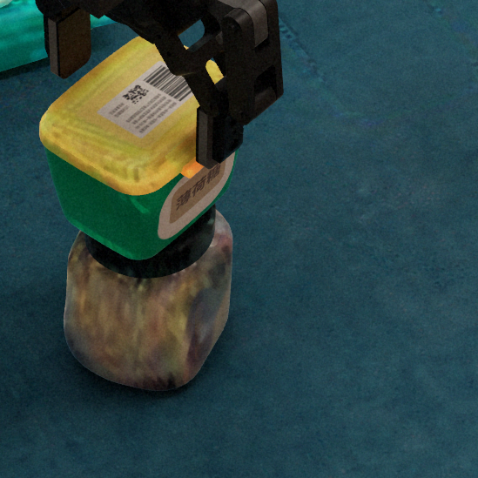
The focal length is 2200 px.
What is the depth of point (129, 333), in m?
1.114
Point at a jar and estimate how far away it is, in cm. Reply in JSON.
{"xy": [114, 336], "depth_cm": 112.0}
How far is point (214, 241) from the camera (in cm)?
111.0
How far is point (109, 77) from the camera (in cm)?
105.7
